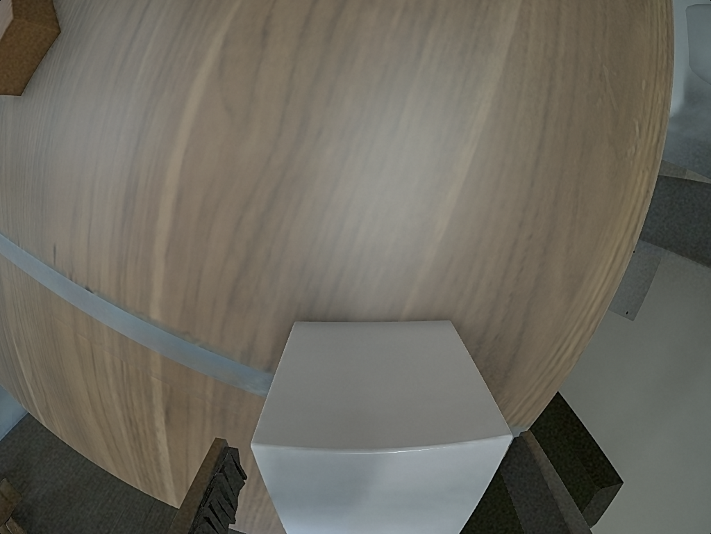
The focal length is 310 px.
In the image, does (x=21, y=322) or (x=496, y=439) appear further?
(x=21, y=322)

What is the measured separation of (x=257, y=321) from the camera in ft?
0.408

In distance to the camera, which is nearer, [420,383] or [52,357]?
[420,383]

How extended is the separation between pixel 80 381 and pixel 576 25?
1.170 feet

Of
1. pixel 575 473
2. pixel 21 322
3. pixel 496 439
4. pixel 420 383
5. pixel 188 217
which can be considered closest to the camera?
pixel 496 439

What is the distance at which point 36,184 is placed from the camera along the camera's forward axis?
0.102m

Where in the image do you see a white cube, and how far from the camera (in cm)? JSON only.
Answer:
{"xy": [403, 410], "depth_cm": 7.4}

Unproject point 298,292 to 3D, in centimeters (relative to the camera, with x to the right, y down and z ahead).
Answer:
(-2.3, 1.0, 12.0)

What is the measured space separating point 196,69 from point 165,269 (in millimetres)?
86

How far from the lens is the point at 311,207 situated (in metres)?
0.110

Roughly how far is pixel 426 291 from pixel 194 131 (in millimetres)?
112

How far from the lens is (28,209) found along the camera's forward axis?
0.347ft

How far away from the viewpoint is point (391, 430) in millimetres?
68

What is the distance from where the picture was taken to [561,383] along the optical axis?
0.138 meters

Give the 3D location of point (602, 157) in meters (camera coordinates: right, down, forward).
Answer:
(0.111, -0.049, 0.100)

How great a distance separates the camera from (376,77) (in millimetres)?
95

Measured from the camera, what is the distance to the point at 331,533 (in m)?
0.078
